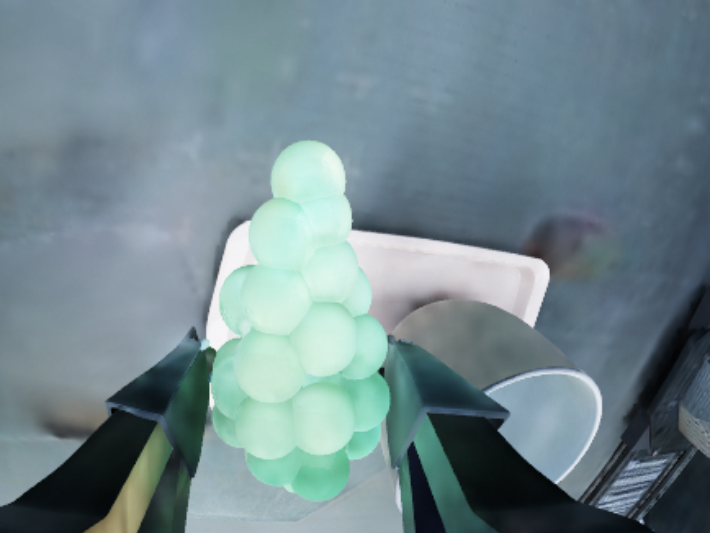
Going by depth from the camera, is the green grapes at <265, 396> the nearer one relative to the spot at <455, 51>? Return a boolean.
true

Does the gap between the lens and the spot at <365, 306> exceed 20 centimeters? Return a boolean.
false

